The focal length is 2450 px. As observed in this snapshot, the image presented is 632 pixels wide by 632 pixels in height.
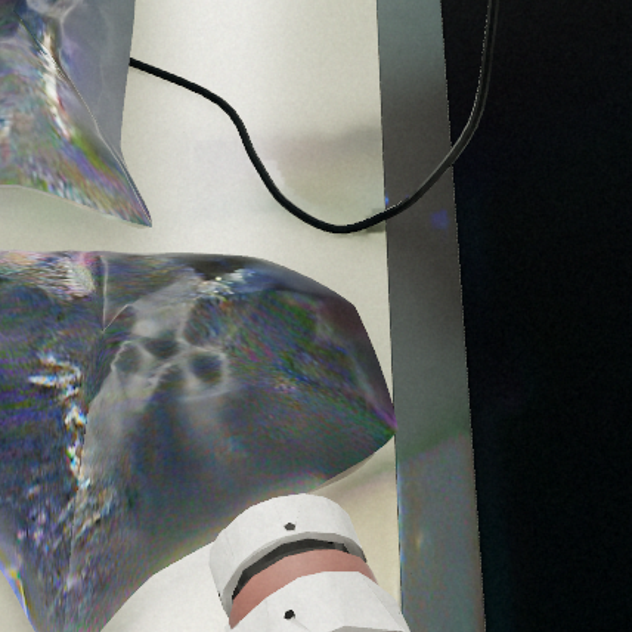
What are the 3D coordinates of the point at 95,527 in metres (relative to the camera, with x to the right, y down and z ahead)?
(-0.109, 0.105, 1.226)

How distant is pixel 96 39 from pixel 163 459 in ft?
1.178

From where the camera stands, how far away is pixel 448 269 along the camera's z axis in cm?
142.0

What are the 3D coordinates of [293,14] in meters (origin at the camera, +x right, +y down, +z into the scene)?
(-0.015, -0.196, 1.595)

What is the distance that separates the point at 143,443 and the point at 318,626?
0.549 meters

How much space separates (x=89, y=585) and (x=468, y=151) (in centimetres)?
42.3

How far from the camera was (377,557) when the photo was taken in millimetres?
1265

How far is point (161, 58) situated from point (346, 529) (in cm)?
86.2

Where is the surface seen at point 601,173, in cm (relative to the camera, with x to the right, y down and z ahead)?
(17.4, -8.7, 148.8)

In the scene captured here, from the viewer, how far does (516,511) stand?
129.5 centimetres

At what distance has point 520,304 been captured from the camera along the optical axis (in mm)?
1408

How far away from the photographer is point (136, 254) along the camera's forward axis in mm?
1313

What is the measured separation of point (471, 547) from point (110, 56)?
41.3 cm

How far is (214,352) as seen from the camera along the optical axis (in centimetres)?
125.9

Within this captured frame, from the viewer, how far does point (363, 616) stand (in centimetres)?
70.7

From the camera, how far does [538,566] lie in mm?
1268

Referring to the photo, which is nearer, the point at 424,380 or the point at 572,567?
the point at 572,567

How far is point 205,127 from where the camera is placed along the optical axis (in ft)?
4.972
